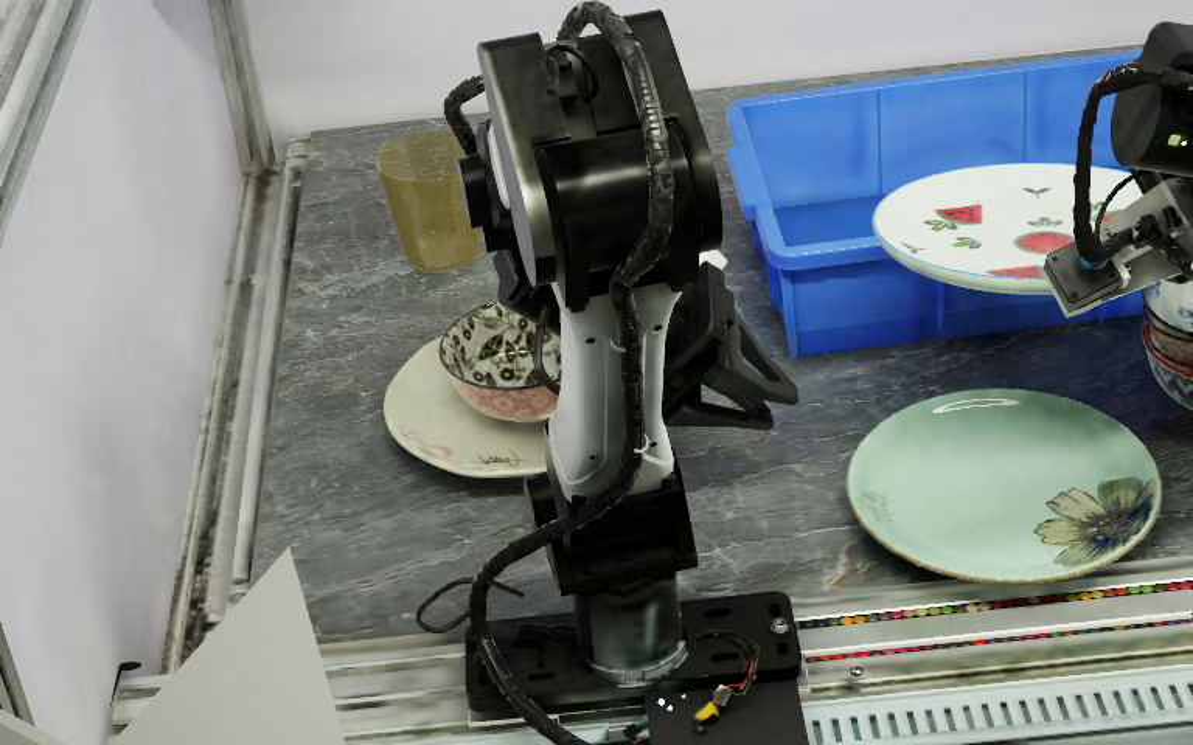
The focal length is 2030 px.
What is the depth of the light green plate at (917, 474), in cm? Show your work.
Real span: about 20.0 cm
Edge pixels: (846, 485), (1161, 485)
Span in pixels = 1161 - 846 = 315 px
Depth = focal length * real span / span in pixels = 2030 * 20.0 / 315 = 128.9 cm
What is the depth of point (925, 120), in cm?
162.7
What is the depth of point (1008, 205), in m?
1.333
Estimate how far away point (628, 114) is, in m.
0.992
